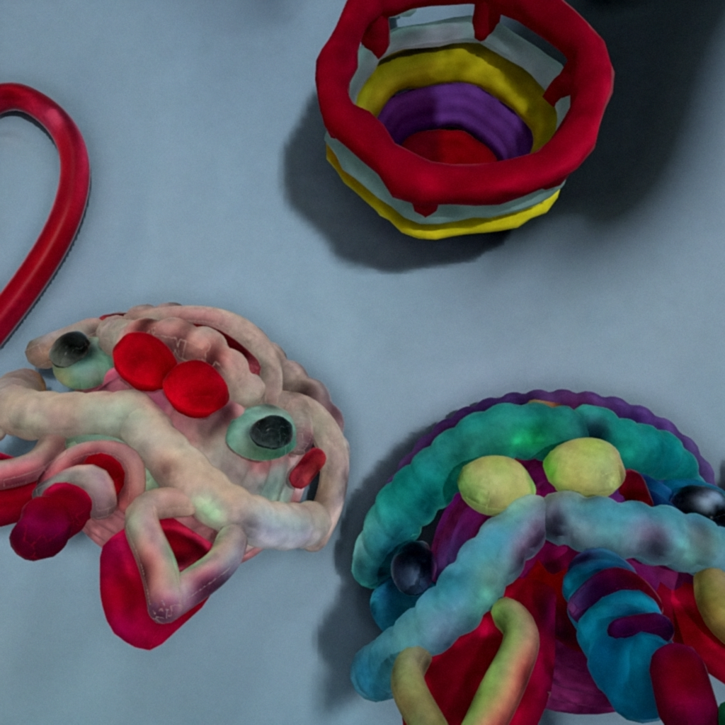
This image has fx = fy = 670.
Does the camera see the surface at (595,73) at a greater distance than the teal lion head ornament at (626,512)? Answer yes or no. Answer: Yes
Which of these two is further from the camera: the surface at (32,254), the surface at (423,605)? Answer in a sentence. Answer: Of the pair the surface at (32,254) and the surface at (423,605), the one farther out is the surface at (32,254).
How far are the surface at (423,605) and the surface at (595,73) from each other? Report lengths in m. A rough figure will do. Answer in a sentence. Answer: The real-world distance between the surface at (423,605) and the surface at (595,73) is approximately 0.13 m.
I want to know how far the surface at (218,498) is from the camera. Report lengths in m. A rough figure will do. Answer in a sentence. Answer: The distance from the camera to the surface at (218,498) is 0.14 m.
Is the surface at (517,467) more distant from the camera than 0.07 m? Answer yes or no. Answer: Yes
